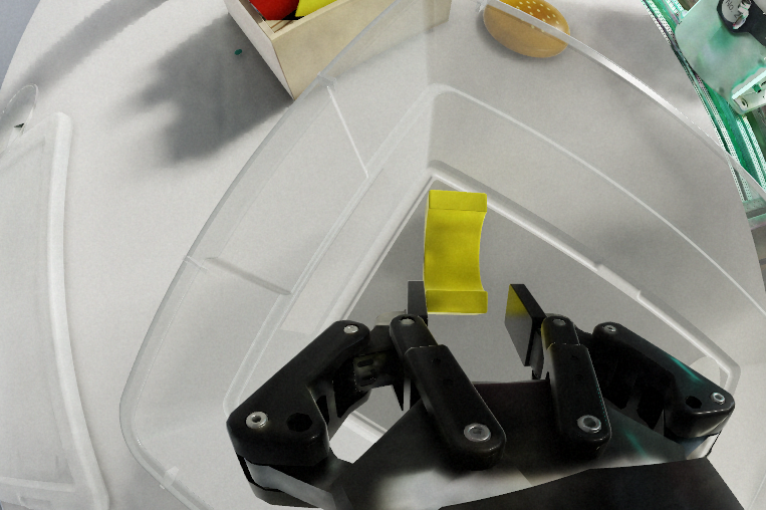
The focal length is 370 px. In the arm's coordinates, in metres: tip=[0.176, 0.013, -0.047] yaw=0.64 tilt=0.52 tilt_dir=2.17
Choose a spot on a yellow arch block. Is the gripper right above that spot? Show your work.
Yellow arch block: at (455, 226)
Spot straight below the gripper: (463, 301)
Gap right in the picture ≈ -0.002 m
Gap up in the picture ≈ 0.040 m
Picture right, in the arm's axes = (cos(yaw), sin(yaw)) = (cos(0.64), sin(0.64)) = (0.802, 0.597)
Picture up, in the arm's axes = (-sin(yaw), cos(yaw)) = (-0.597, 0.802)
Move = gap right × picture right + gap up × picture up = -0.002 × (0.802, 0.597) + 0.040 × (-0.597, 0.802) = (-0.025, 0.031) m
Target = tip + move = (0.176, 0.013) + (-0.025, 0.031) = (0.151, 0.044) m
Distance to move = √((-0.025)² + 0.031²) = 0.040 m
Lined up (within 0.02 m)? 0.040 ≥ 0.02, so no
